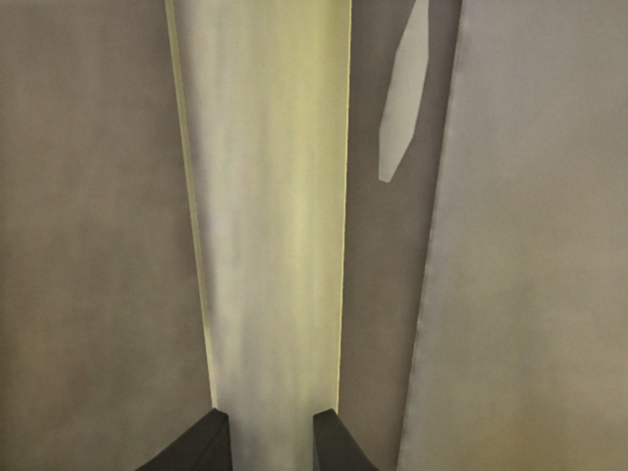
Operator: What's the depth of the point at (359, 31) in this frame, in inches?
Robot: 4.4
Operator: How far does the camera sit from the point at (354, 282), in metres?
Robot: 0.138
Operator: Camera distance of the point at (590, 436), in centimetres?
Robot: 14.8
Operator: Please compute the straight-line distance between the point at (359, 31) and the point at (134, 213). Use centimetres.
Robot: 6.4
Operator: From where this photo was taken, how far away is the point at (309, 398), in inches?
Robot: 4.1
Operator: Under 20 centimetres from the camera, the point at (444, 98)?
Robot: yes
